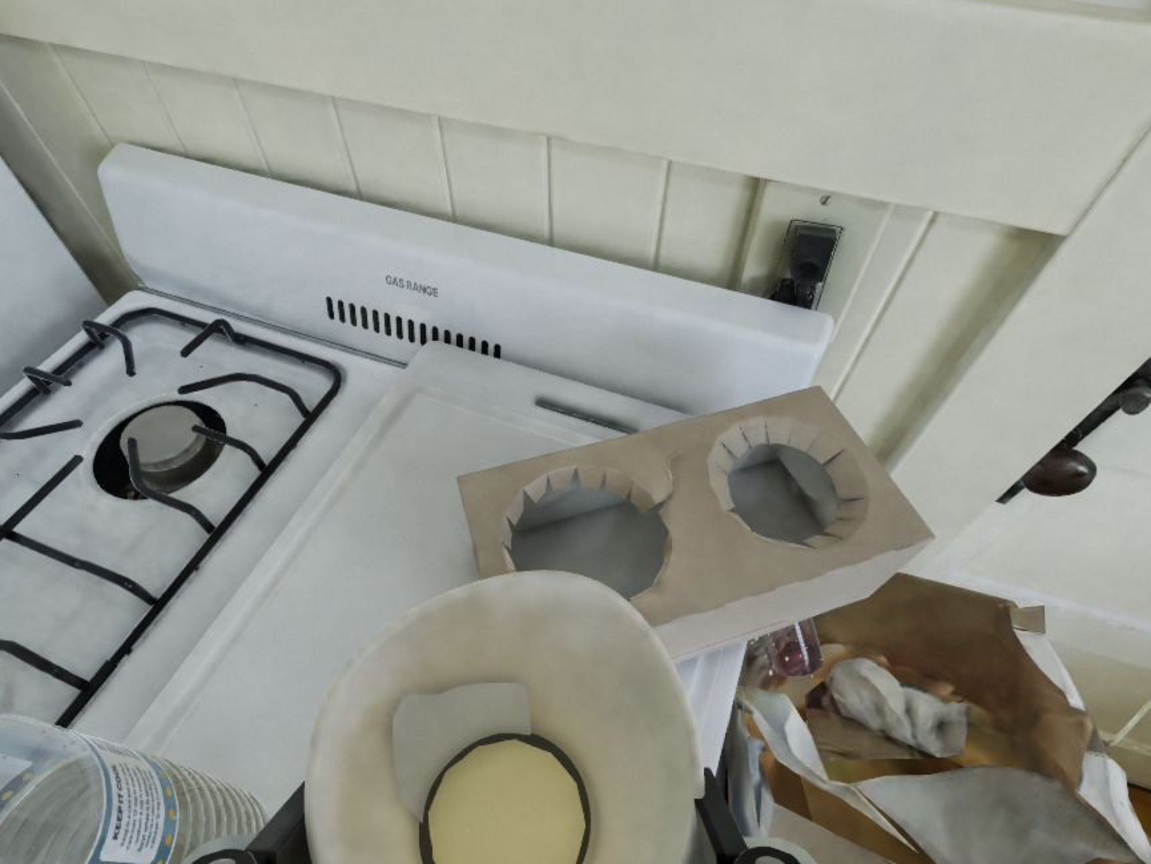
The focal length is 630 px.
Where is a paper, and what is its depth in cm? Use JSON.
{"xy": [1031, 814], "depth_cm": 44.5}
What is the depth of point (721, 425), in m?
0.35
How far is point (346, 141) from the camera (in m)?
0.48
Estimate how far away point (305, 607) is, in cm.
36.8
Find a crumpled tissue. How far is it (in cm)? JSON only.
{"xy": [913, 707], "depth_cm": 52.6}
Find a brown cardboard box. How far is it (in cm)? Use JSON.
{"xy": [757, 495], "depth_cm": 41.5}
